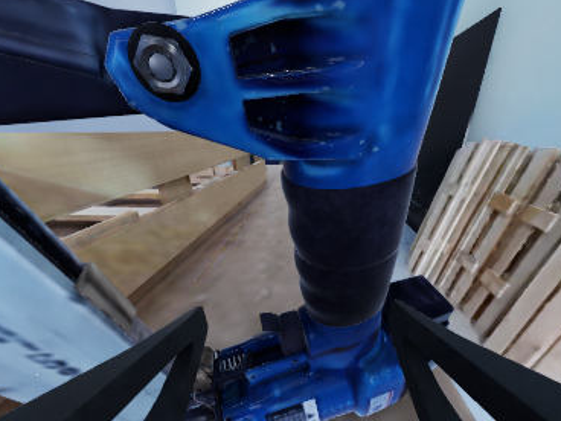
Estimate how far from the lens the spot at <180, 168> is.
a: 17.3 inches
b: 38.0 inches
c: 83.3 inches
a: 17.3 inches
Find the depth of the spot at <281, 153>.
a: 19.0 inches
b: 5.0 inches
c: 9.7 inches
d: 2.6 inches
d: 2.6 inches
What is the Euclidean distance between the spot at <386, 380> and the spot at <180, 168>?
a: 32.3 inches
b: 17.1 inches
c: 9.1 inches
b: 17.1 inches
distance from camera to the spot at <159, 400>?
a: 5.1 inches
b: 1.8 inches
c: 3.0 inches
c: 3.0 inches
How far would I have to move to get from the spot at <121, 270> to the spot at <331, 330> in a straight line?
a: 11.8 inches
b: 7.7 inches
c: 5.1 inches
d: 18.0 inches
a: 11.8 inches
